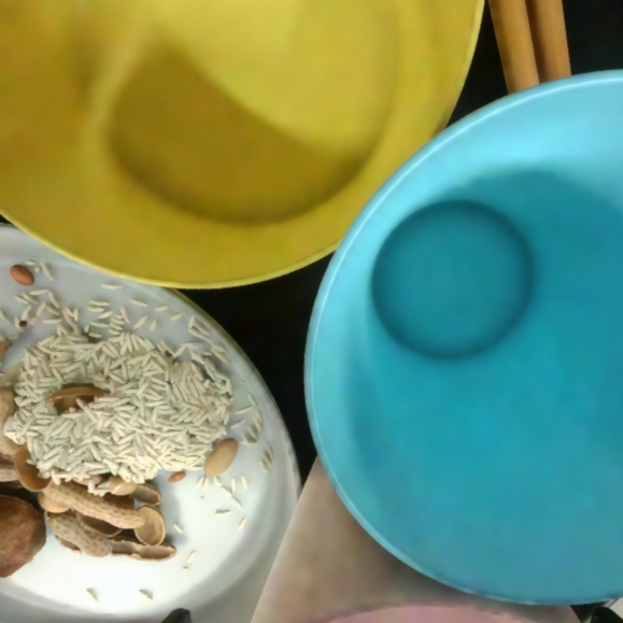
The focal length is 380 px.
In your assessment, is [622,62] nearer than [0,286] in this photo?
Yes

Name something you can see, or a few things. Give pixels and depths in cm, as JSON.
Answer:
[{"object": "blue cup", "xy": [540, 426], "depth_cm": 8.8}]

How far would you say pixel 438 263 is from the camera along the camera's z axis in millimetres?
122

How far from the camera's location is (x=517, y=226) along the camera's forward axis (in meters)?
0.11

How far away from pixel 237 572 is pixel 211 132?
0.563 feet

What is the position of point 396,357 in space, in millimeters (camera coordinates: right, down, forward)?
(29, 15, 117)

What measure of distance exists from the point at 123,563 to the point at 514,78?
228 mm

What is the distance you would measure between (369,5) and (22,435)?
0.583 feet

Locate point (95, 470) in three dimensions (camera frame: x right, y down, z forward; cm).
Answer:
(-7.2, 5.5, 14.2)

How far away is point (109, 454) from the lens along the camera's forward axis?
143mm

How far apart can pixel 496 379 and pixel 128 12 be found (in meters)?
0.15

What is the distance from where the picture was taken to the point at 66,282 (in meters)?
0.14

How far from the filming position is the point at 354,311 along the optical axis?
0.09 meters

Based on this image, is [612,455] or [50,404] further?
[50,404]

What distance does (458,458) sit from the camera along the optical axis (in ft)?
0.28

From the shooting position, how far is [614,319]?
0.274 feet

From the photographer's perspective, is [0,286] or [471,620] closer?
[471,620]

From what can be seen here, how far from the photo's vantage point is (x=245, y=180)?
0.12 metres
